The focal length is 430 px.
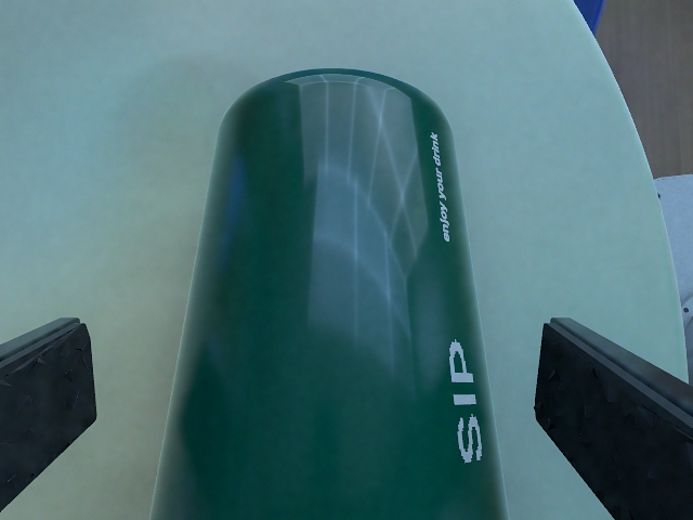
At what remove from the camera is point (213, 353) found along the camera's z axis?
7.9 centimetres

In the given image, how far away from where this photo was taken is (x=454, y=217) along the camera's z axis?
9.6 centimetres

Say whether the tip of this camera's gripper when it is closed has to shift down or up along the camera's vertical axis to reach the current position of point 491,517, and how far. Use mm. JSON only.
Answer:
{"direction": "down", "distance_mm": 22}

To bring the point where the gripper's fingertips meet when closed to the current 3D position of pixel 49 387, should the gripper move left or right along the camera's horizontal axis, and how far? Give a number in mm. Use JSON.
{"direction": "left", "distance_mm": 47}

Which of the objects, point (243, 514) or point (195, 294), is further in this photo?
point (195, 294)

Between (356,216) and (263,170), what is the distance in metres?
0.023

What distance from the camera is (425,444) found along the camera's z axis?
7.1 centimetres

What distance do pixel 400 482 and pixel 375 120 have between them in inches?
2.70

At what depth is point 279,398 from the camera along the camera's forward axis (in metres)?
0.071

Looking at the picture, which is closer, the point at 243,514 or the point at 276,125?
the point at 243,514

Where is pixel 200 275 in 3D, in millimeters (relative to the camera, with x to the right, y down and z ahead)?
(-31, 3, 91)

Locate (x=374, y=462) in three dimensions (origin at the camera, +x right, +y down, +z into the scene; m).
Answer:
(0.004, 0.032, 0.068)

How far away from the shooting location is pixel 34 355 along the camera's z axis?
0.244 feet

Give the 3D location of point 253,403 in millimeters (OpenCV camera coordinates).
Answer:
(-16, 24, 72)

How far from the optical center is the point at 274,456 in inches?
2.68

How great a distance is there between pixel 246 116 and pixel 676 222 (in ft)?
2.207

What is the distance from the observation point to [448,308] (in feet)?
0.276

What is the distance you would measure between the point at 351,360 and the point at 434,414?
0.057 feet

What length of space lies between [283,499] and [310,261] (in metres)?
0.039

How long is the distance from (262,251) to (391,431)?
1.55 inches

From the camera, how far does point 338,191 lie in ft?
0.274

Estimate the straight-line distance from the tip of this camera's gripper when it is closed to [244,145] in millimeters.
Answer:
52

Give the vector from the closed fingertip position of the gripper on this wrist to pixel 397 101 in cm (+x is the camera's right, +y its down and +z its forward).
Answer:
(1.8, -5.9, 0.3)

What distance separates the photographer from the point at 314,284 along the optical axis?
3.03 inches
